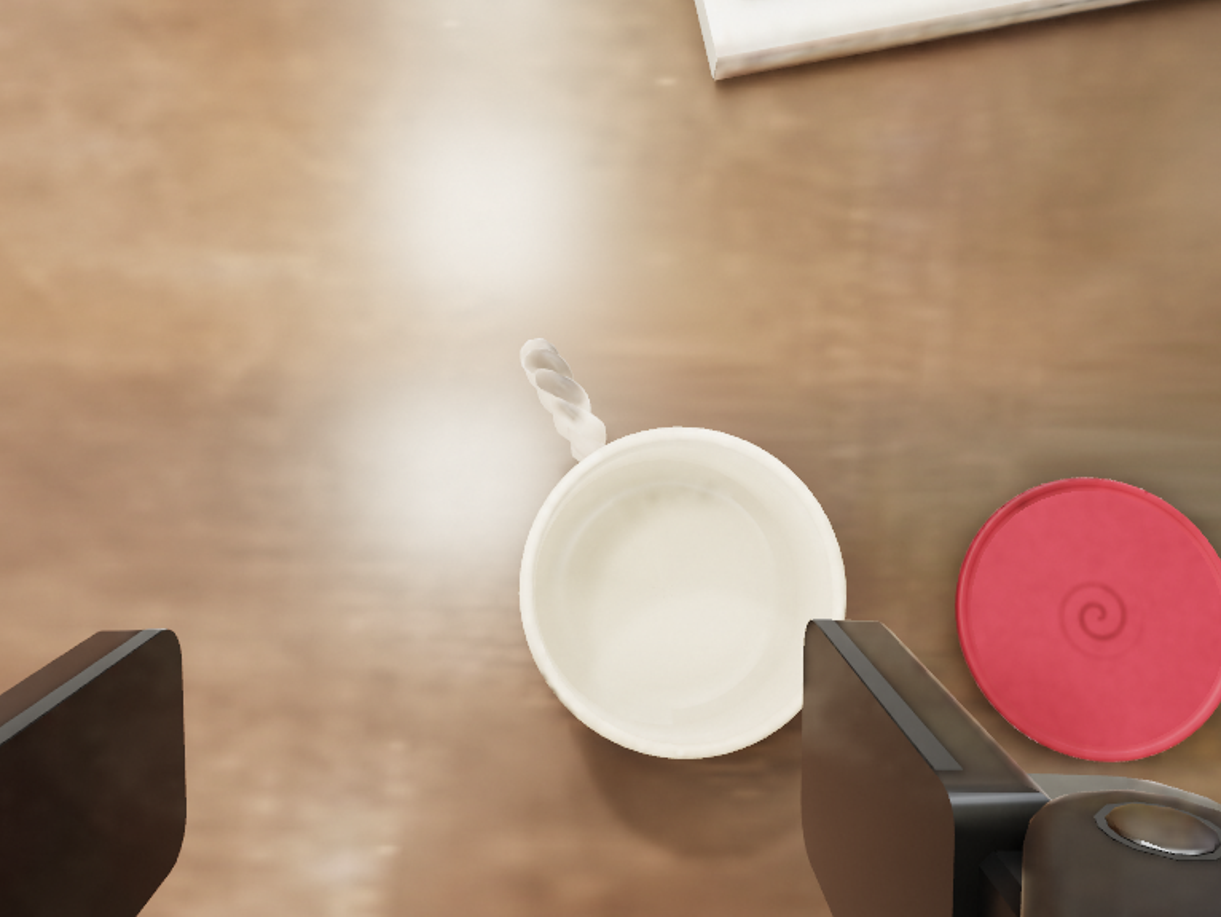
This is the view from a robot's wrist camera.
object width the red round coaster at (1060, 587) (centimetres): 8.9
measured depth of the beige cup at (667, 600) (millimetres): 324
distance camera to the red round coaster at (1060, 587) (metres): 0.324
